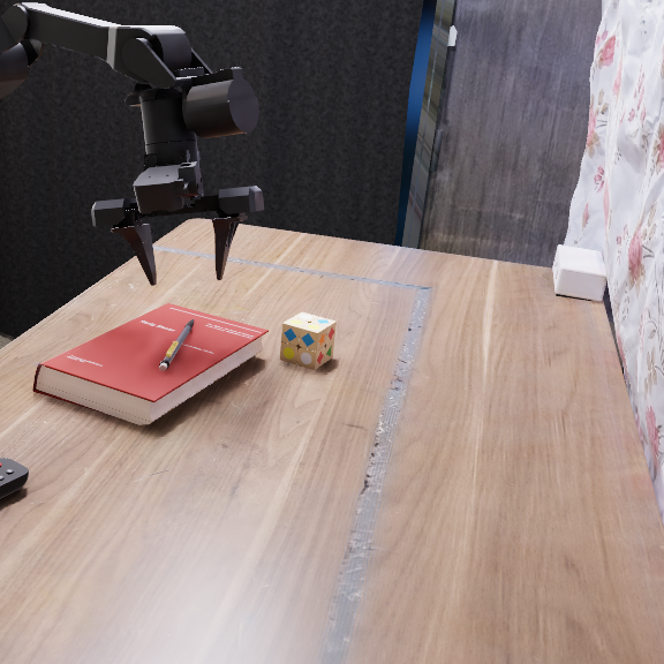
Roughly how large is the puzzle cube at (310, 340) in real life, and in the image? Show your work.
Real span ≈ 6.8 cm
Opposite edges: (281, 337), (334, 344)
Span in the image = √((334 − 281)² + (344 − 337)²) = 53 px
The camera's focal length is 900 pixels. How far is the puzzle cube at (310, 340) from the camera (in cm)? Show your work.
Distance from the camera = focal length × real span ÷ span in the image = 900 × 6.8 ÷ 53 = 115.5 cm
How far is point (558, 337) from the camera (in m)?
1.242
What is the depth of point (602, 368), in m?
1.150
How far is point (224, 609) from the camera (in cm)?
66.7
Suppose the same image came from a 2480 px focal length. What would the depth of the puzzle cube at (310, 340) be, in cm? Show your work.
Distance from the camera = focal length × real span ÷ span in the image = 2480 × 6.8 ÷ 53 = 318.2 cm
